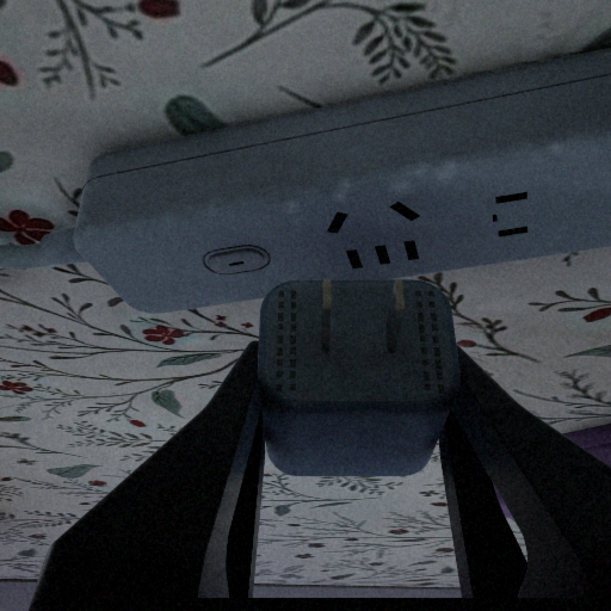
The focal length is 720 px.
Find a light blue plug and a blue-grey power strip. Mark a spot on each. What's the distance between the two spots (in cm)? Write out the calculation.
Light blue plug: at (343, 393), depth ≈ 13.3 cm
Blue-grey power strip: at (252, 191), depth ≈ 16.8 cm
Gap in the image plane ≈ 4.7 cm
Depth gap = 16.8 - 13.3 = 3.5 cm
Distance = √(gap in the image plane² + depth gap²) = √(4.7² + 3.5²) = 5.9 cm
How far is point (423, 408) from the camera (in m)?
0.132
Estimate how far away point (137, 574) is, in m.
0.082
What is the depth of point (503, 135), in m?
0.156
